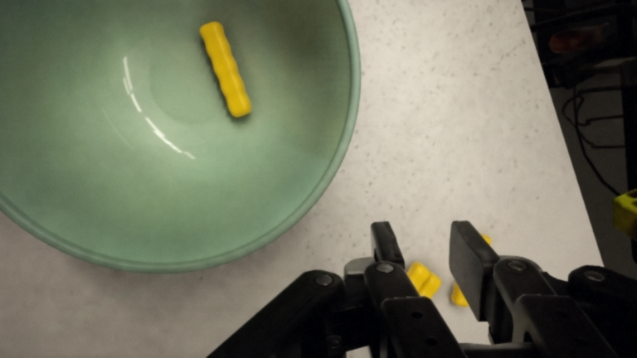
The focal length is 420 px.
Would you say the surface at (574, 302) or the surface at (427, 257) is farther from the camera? the surface at (427, 257)
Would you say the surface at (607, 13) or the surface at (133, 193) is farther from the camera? the surface at (607, 13)
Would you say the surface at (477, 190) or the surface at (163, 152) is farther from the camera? the surface at (477, 190)
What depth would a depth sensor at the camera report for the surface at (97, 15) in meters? about 0.217 m
